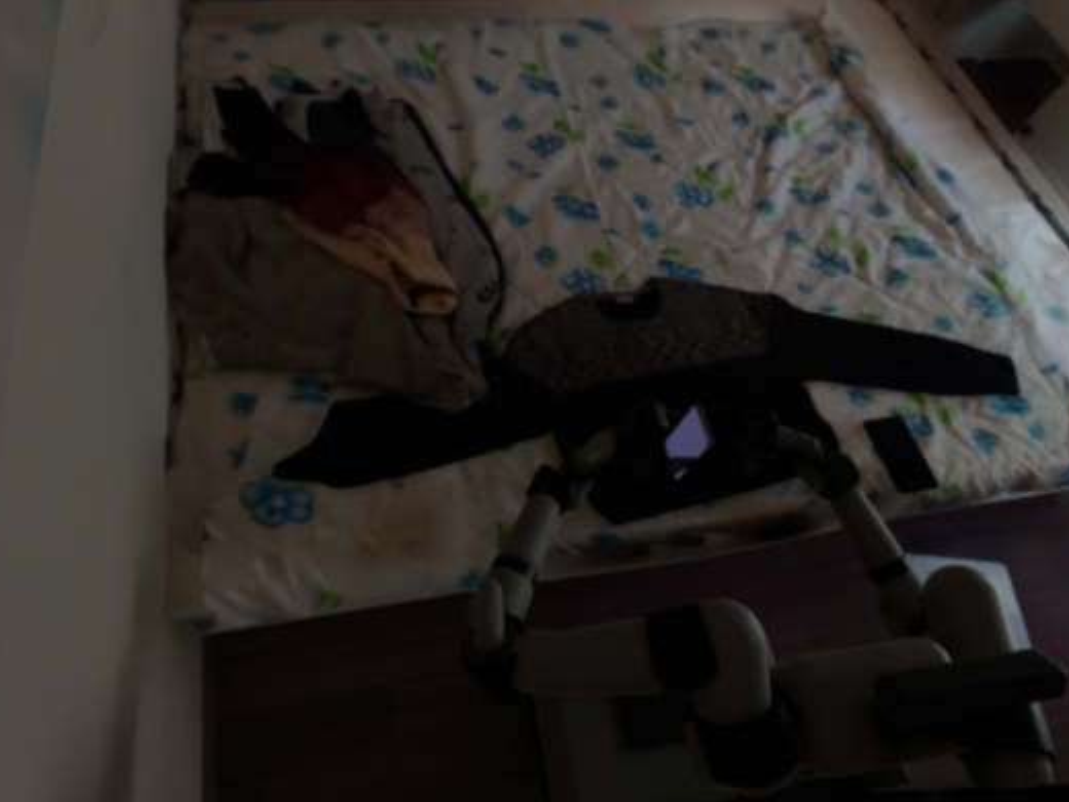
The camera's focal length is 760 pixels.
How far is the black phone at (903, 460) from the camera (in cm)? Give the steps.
True size: about 14.8 cm
Opposite edges: (881, 417), (920, 491)
Apparent size = sqrt((920 - 881)^2 + (491 - 417)^2) = 84 px
Distance = focal length * true size / apparent size = 760 * 14.8 / 84 = 133.9 cm
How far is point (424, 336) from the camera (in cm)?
138.5
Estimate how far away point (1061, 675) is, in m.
0.70
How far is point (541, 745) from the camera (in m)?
1.40
